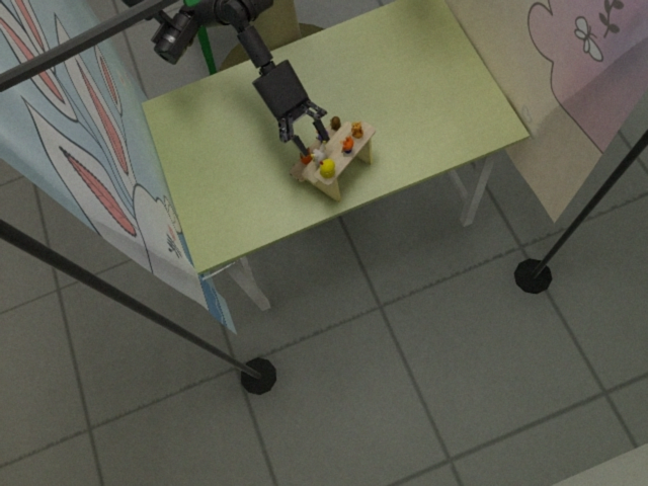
The distance between the camera and the spot at (490, 273) comes out to 2.17 meters.
The distance between the camera and the spot at (457, 275) comes out to 2.19 meters.
The distance between the camera and the spot at (112, 326) comes out to 2.27 meters.
The distance between the camera and the spot at (346, 82) comes out to 1.68 meters.
